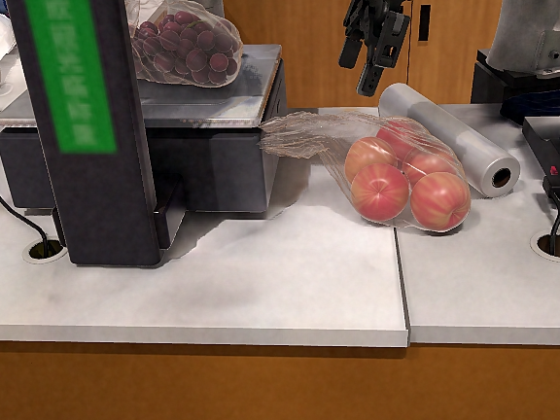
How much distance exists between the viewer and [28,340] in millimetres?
738

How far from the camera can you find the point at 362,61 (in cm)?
249.8

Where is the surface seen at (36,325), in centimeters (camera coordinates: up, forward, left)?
(-13.1, 72.4, 27.6)

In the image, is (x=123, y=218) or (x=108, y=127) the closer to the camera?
(x=108, y=127)

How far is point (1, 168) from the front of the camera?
105.0cm

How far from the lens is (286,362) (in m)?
0.743

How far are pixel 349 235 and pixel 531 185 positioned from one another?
29.5 centimetres

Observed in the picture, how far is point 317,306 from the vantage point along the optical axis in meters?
0.726

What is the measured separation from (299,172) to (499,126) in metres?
0.369

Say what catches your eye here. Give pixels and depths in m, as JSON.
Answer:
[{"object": "black cable", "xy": [45, 248], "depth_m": 0.859}, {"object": "black power cord", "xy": [553, 194], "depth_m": 0.832}]

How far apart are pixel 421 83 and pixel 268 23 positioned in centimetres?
64.5

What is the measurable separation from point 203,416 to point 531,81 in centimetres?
88.1

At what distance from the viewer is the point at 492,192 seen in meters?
0.890

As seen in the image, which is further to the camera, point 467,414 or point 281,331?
point 467,414

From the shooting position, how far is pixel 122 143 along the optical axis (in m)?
0.713

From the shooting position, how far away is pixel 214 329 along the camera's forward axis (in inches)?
27.81

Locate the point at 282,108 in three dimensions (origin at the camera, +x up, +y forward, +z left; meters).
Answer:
(0.165, 1.037, -0.004)

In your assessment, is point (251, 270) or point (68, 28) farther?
point (251, 270)
